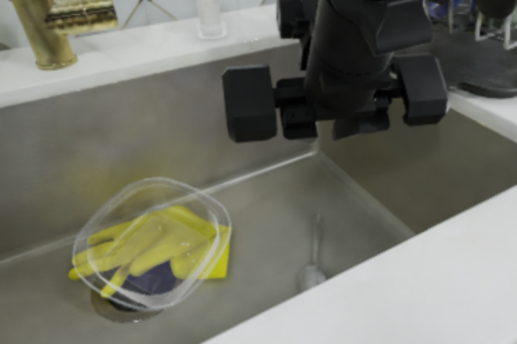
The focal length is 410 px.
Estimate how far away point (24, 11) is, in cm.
46.7
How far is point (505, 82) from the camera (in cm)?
45.1
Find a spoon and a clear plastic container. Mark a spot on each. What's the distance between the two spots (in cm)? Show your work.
Spoon: at (317, 274), depth ≈ 53.3 cm
Clear plastic container: at (143, 260), depth ≈ 55.2 cm
Offset across the image ≈ 23.3 cm
Depth offset = 55.2 - 53.3 = 1.9 cm
Total distance = √(offset across the image² + depth offset²) = √(23.3² + 1.9²) = 23.4 cm
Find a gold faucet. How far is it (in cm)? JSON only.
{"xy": [33, 15], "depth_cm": 47.1}
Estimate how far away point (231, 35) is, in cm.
60.2
